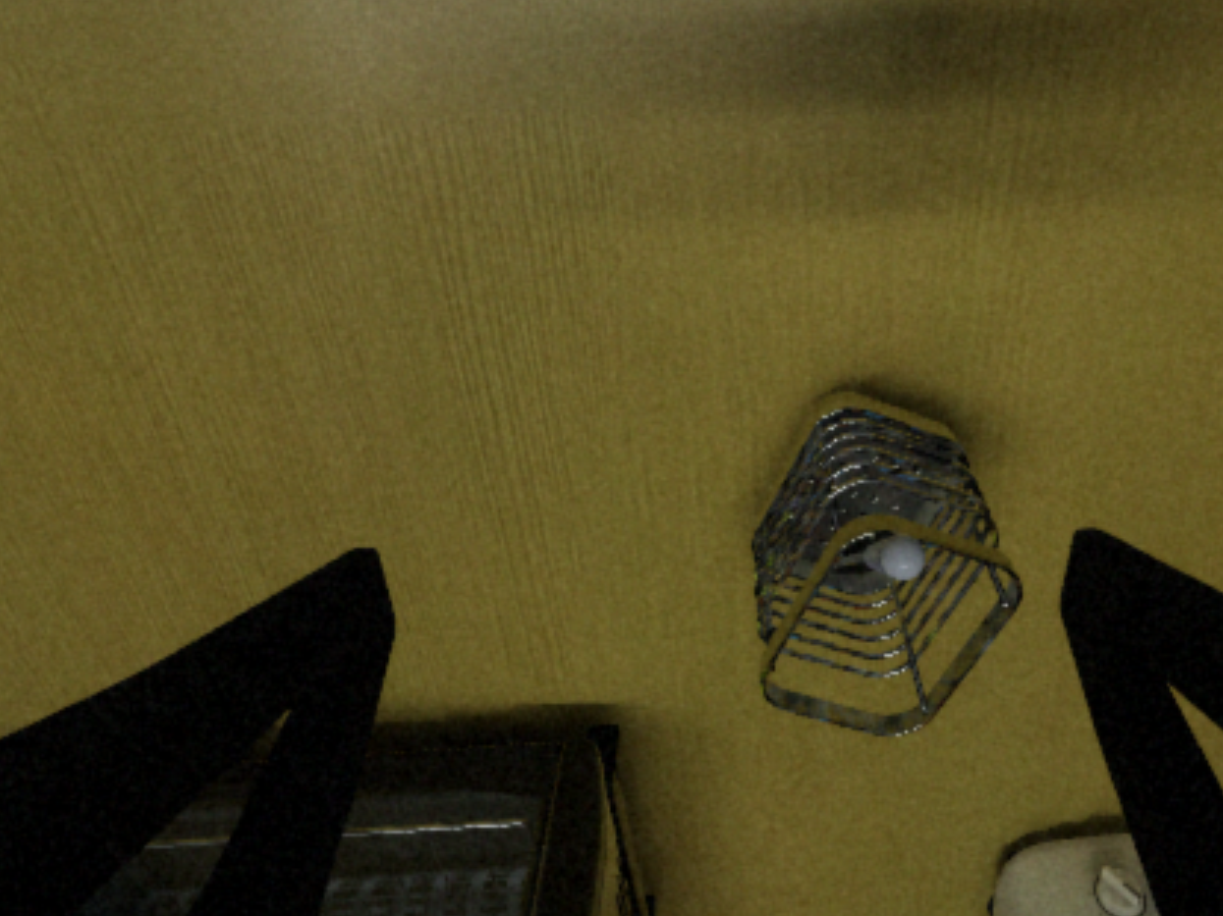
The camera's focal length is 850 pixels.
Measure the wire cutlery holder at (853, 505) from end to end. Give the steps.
True size ~ 13.4 cm
Endpoints: (833, 723), (934, 421)
Apparent size = sqrt((934 - 833)**2 + (723 - 421)**2) = 318 px
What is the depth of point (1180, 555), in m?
0.446
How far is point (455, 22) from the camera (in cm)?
31.5
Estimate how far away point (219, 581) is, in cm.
44.1
